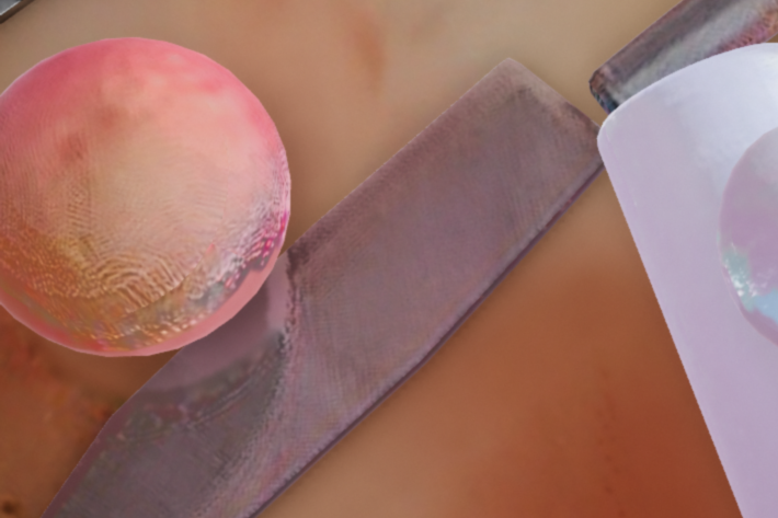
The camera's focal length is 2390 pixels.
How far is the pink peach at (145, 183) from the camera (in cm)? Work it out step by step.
Real size ≈ 7.3 cm
Endpoints: (145, 38), (145, 355)
Size in pixels = 355 - 38 = 317 px
Distance = focal length × real size / size in pixels = 2390 × 7.3 / 317 = 55.0 cm
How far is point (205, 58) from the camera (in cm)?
55.8
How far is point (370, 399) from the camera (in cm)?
57.0
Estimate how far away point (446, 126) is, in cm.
57.9
